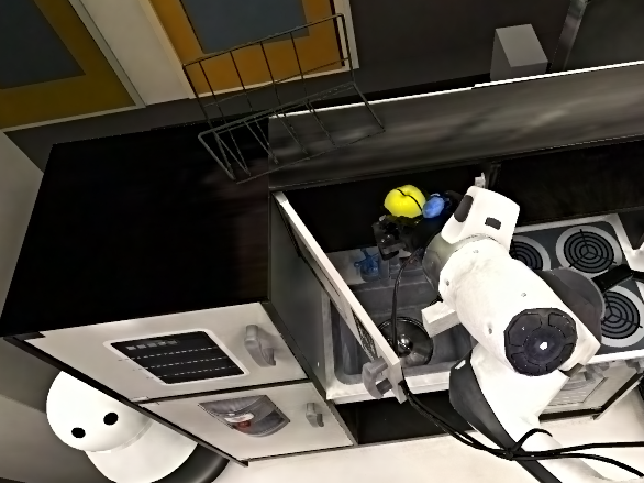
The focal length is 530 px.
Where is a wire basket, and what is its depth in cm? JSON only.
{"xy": [346, 40], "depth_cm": 66.9}
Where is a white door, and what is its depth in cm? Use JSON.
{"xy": [165, 344], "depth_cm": 65.2}
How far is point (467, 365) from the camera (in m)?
0.570
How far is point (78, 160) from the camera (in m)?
0.705
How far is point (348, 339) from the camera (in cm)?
96.9
